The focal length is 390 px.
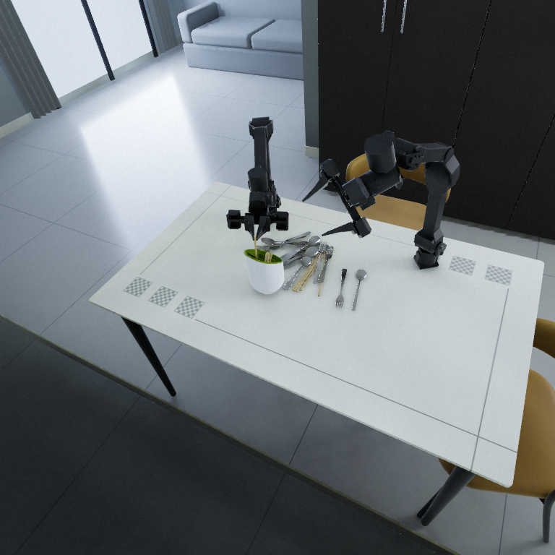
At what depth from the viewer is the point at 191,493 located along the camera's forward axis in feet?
5.275

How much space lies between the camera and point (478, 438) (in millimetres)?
945

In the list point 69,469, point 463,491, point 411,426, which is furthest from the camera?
point 69,469

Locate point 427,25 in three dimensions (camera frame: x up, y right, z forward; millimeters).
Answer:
(1245, 741, 1942)

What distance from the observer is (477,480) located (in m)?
1.146

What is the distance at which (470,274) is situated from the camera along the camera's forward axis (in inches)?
51.32

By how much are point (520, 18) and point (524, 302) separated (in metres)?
1.394

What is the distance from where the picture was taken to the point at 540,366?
6.110ft

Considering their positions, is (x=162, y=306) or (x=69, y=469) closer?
(x=162, y=306)

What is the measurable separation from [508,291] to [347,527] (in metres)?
1.039

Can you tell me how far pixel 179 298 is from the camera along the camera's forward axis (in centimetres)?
134.0

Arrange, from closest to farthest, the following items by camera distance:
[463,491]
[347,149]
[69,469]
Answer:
[463,491] → [69,469] → [347,149]

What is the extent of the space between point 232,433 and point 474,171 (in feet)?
6.501

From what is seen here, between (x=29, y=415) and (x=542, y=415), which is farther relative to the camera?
(x=29, y=415)

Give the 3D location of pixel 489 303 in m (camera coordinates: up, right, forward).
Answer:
(-0.082, 0.656, 1.216)

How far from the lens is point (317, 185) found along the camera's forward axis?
87.4cm

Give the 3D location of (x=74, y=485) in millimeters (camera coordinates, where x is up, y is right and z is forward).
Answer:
(-884, -862, 1665)

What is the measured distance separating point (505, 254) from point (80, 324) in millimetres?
2166

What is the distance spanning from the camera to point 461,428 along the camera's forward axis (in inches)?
37.98

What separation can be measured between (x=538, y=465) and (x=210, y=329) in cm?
105.2

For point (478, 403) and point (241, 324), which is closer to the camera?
point (478, 403)

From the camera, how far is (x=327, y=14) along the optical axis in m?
2.119

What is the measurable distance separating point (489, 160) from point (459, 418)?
1781 mm
